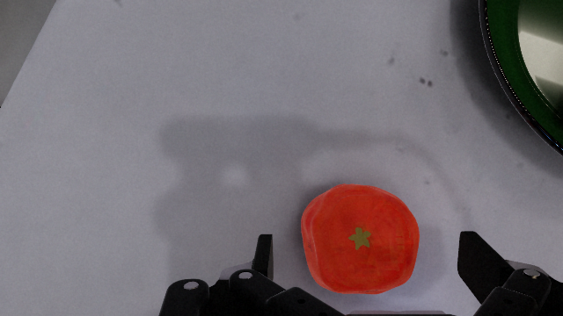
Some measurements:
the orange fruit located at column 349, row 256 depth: 20.1 centimeters
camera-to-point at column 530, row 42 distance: 26.5 centimeters
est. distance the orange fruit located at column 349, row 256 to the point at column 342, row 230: 1.3 centimeters
